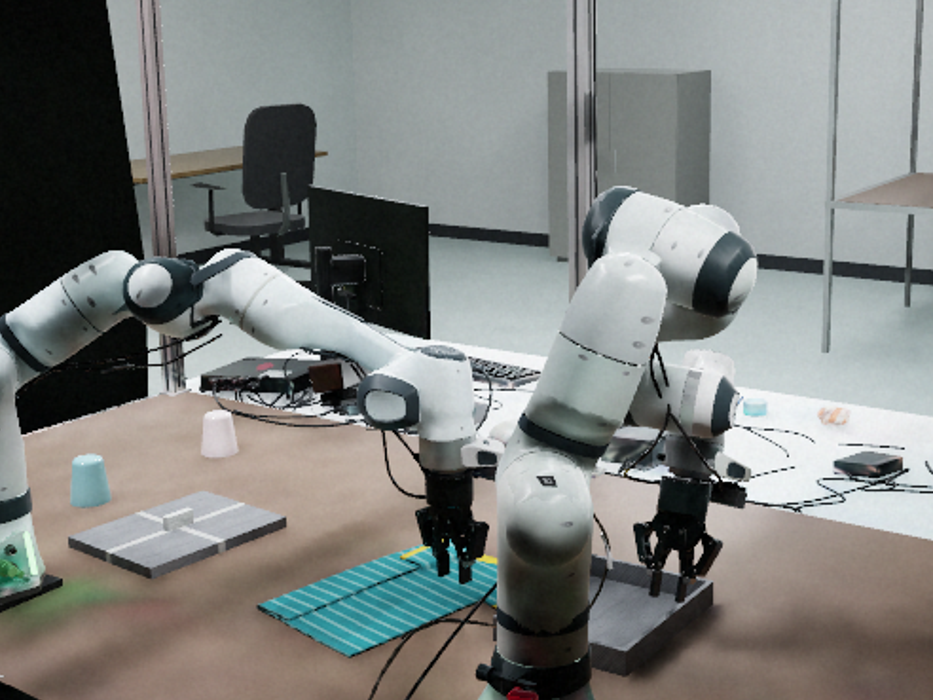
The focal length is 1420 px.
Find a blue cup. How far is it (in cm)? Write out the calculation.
Location: (90, 469)
Endpoints: (91, 455), (91, 506)
Span in pixels = 506 − 455 = 51 px
Physical span ≈ 9.6 cm
Depth = focal length × physical span ÷ span in pixels = 1420 × 9.6 ÷ 51 = 267.3 cm
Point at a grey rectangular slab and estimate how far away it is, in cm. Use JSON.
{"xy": [171, 522], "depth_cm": 251.0}
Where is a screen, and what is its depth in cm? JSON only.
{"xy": [342, 228], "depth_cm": 364.8}
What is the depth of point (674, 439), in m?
2.086
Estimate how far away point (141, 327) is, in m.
3.505
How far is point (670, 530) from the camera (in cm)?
209.4
